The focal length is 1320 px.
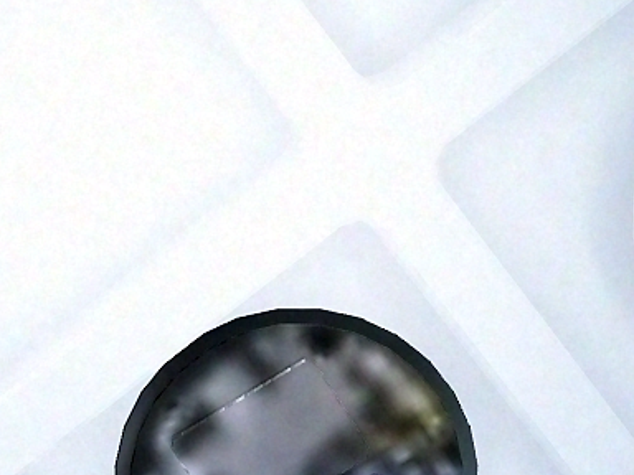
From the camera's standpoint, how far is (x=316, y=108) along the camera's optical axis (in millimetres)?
169

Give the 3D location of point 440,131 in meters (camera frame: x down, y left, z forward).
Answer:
(-0.014, -0.016, 0.171)

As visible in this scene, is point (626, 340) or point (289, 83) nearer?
point (289, 83)

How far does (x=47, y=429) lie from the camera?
171 millimetres

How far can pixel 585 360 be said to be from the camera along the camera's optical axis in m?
0.20

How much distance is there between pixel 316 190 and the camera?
0.559ft

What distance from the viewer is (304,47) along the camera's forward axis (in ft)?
0.55

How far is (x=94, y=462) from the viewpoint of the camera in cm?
18.8

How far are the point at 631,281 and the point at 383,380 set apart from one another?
0.132 feet

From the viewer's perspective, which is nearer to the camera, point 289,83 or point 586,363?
point 289,83

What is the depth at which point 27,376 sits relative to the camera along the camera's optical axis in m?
0.17

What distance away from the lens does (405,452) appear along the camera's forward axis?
18.4 cm

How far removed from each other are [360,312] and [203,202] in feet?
0.09

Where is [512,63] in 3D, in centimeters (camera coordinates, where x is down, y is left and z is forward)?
(-2.2, -2.5, 17.1)

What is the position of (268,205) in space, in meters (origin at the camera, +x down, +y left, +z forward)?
(-0.004, 0.006, 0.170)

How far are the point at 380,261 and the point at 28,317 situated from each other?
0.165 ft

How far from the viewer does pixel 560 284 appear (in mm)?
193

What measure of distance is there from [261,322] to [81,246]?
27 millimetres

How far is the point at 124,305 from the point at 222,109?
0.102 feet
